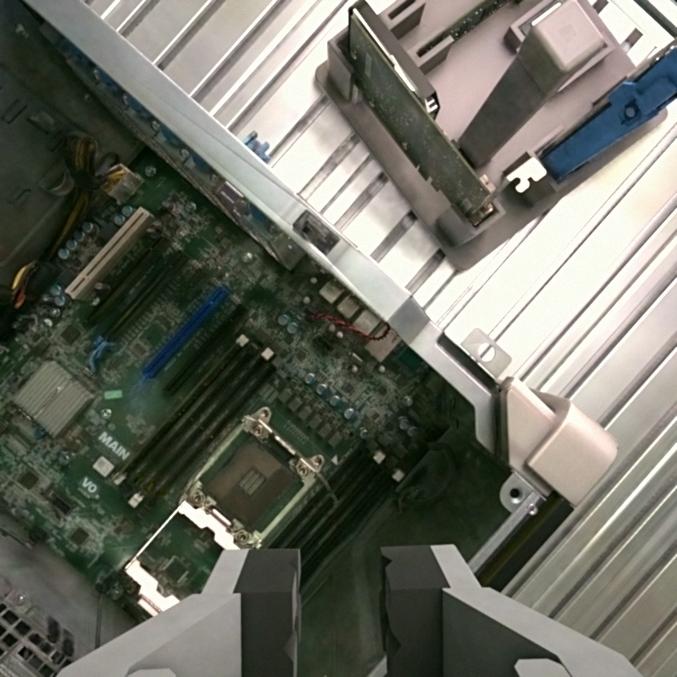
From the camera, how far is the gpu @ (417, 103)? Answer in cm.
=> approx. 27 centimetres
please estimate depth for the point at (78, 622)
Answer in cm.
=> approx. 34 centimetres
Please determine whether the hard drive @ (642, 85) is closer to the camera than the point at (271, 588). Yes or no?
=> no
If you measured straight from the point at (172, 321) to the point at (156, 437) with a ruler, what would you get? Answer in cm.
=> approx. 9 centimetres
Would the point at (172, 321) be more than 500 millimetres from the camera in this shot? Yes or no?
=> no
